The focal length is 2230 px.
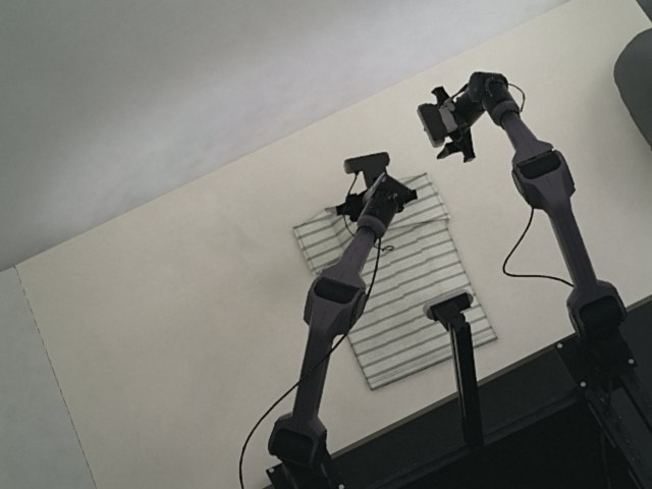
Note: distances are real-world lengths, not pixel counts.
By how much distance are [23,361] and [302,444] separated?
0.681 m

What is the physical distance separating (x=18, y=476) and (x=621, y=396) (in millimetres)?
1495

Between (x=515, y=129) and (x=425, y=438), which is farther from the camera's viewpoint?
(x=425, y=438)

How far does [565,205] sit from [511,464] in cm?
51.8

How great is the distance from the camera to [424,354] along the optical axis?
436.5 centimetres

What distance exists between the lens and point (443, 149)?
444.4 cm

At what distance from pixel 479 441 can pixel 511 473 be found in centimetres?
8.6

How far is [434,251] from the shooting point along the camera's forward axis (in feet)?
14.689

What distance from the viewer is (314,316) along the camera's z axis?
13.269ft

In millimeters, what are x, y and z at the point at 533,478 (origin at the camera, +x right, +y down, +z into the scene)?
(392, 442, 4219)

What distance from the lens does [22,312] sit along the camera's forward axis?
4.509 metres

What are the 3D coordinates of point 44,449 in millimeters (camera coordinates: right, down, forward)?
(-550, 401, 4349)

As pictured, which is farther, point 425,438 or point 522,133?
point 425,438

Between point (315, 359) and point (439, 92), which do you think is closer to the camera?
point (315, 359)

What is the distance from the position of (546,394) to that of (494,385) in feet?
0.400

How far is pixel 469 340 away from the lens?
3.886 m

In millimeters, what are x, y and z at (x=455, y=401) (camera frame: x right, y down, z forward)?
(300, 363, 5142)

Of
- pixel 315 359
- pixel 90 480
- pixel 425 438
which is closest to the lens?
pixel 315 359

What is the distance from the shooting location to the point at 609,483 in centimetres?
418.9

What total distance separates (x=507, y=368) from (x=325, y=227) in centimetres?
48.5

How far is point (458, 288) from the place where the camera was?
4.428m

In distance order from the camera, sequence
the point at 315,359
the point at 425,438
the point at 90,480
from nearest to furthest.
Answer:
the point at 315,359 → the point at 90,480 → the point at 425,438

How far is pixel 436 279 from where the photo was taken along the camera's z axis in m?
4.444
